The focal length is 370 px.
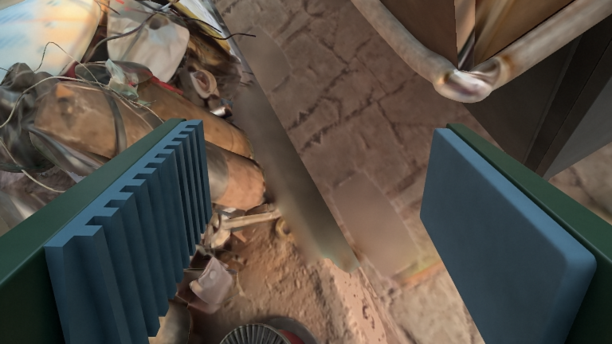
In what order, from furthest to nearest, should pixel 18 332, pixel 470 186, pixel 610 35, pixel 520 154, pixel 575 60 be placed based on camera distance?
1. pixel 520 154
2. pixel 575 60
3. pixel 610 35
4. pixel 470 186
5. pixel 18 332

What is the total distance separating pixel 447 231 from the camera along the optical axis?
7.1 centimetres

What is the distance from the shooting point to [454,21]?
0.271 m

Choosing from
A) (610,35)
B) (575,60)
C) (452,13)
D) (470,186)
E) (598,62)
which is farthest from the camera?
(575,60)

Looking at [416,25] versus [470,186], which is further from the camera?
[416,25]

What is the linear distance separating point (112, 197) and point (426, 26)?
0.350 meters

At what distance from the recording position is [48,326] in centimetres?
3.8

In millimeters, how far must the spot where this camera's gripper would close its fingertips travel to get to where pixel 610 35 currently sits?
431

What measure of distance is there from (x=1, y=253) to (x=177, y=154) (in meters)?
0.032

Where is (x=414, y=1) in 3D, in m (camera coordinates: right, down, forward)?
(0.096, -0.151, 0.324)

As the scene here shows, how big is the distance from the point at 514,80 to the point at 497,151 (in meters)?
0.622

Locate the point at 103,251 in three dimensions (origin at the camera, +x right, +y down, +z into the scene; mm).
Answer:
(-23, 9, 41)

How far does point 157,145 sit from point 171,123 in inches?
0.52

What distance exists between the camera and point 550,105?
55.5 cm

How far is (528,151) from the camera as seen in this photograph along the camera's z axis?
2.466ft

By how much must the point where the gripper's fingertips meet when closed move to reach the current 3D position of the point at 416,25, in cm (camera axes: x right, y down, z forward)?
(10.9, -14.7, 28.3)

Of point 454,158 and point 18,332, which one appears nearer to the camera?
point 18,332

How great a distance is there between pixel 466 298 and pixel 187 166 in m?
0.055

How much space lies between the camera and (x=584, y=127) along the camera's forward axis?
563 mm

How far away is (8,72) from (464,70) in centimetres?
65.6

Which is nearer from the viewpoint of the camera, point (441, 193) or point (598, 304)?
point (598, 304)

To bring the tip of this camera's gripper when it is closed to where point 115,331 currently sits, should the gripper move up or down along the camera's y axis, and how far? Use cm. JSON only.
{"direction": "down", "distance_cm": 1.9}

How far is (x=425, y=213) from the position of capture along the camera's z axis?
0.083 m

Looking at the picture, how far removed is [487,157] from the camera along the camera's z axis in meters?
0.062

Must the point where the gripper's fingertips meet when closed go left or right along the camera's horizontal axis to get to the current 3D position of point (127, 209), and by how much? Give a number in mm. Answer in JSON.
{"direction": "left", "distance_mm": 25}

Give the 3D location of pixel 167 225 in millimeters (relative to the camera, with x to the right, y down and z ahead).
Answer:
(-23, 9, 62)

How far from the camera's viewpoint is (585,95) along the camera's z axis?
46.3 cm
